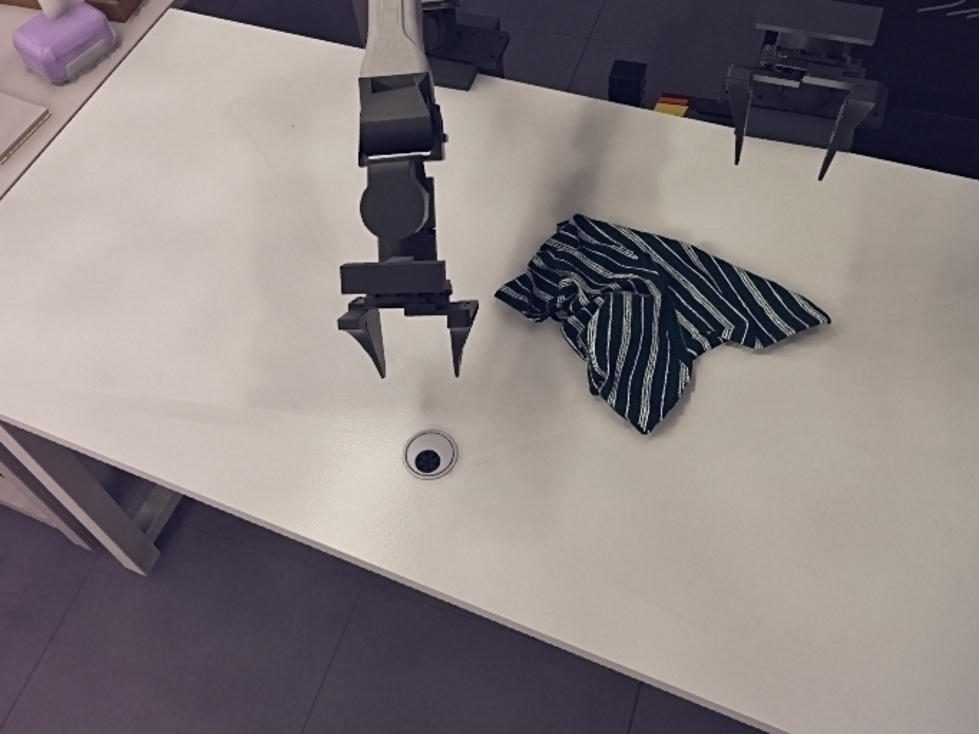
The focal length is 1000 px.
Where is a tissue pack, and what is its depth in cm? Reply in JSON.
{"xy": [65, 35], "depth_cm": 145.6}
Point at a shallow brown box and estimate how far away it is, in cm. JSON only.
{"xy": [112, 15], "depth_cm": 155.2}
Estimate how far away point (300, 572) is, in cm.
179.3
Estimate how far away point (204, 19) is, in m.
1.542
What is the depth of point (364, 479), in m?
1.052
